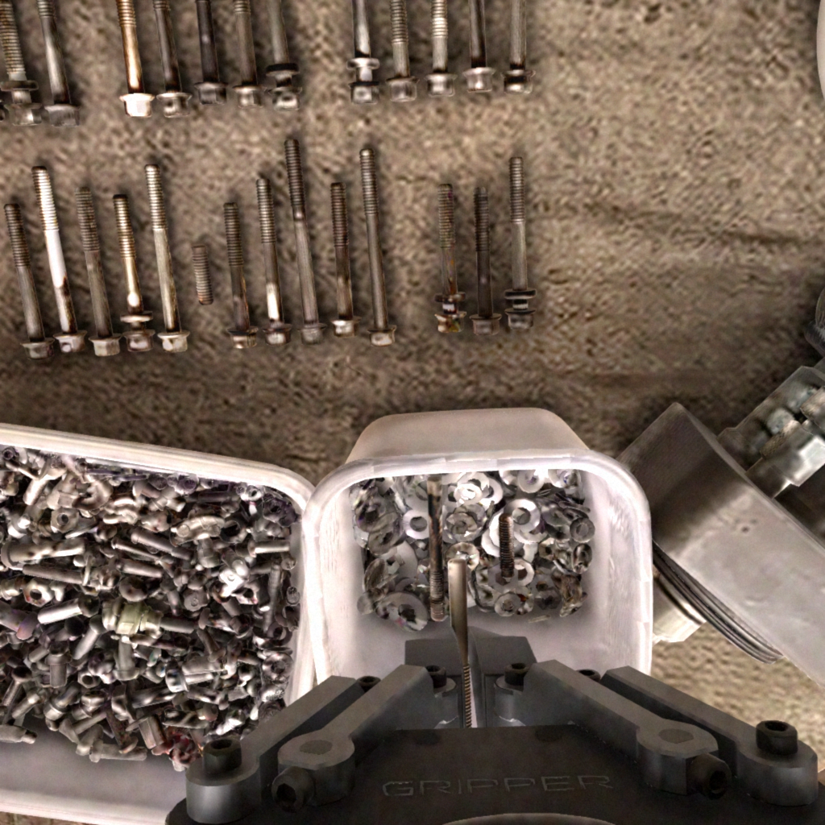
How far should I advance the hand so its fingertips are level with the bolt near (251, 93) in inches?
That'd be 1.1 inches.

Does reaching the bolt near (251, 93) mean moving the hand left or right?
For the bolt near (251, 93), it's left.

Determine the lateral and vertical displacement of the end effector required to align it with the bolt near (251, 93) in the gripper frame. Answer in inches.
The gripper should go 2.5 inches left and 6.3 inches up.

